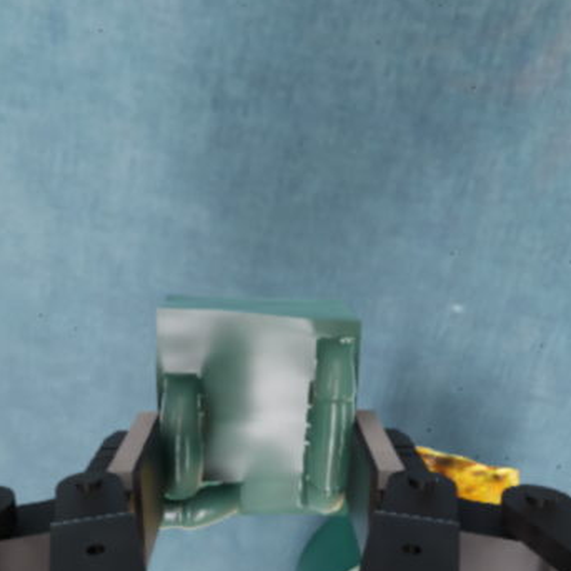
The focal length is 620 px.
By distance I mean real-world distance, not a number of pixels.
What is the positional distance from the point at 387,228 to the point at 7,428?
0.187m

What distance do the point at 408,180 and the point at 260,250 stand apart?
6.4cm

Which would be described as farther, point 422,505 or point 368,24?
point 368,24

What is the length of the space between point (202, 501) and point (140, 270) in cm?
13.7

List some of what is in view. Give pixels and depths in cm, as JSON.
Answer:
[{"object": "green rectangle", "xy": [222, 446], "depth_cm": 15.1}]

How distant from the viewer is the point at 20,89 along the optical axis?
0.246 metres

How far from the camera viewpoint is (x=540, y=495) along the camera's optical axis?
103 mm

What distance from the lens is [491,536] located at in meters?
0.101

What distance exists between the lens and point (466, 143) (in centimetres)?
25.9

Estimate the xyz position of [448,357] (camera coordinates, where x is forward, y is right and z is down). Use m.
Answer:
(0.272, 0.070, 0.032)

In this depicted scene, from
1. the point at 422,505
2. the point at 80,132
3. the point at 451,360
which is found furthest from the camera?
the point at 451,360

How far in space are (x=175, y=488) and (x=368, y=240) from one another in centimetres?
15.2

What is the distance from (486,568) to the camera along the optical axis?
0.102 meters

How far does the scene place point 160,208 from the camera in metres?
0.256

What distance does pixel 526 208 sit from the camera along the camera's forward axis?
0.264 meters

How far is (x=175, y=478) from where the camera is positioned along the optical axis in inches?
5.35

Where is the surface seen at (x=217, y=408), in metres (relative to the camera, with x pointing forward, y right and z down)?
(0.149, -0.017, 0.031)

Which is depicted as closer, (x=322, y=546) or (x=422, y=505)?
(x=422, y=505)
